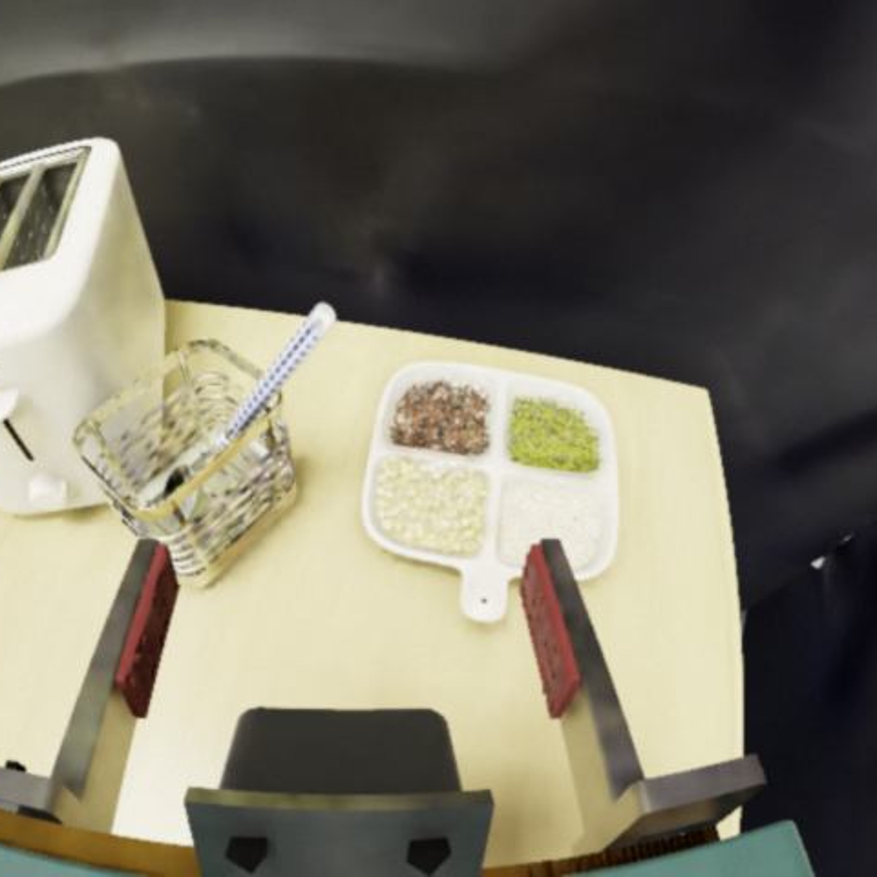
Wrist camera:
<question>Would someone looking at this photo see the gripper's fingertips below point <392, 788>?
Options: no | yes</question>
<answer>no</answer>
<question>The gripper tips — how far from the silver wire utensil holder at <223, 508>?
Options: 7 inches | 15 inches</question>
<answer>7 inches</answer>
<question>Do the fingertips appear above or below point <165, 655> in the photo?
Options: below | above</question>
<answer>above</answer>
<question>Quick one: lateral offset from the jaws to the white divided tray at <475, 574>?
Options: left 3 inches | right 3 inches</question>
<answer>right 3 inches</answer>
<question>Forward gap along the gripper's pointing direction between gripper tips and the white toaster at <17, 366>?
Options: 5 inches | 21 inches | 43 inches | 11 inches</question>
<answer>5 inches</answer>
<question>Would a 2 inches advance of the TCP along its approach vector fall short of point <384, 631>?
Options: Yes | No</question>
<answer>Yes</answer>
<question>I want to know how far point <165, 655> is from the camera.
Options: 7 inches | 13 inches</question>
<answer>13 inches</answer>
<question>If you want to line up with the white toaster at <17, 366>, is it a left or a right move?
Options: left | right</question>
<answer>left</answer>
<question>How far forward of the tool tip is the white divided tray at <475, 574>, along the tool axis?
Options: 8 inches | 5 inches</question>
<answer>5 inches</answer>
